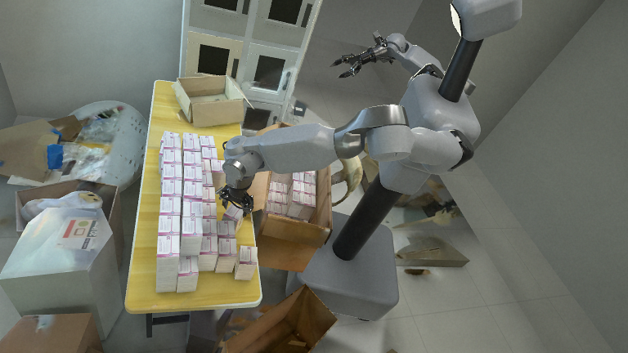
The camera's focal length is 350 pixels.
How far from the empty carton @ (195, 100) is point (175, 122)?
19cm
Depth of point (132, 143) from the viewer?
162cm
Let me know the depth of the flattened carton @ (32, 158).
141cm
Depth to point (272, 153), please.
79cm
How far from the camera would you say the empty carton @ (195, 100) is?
156cm
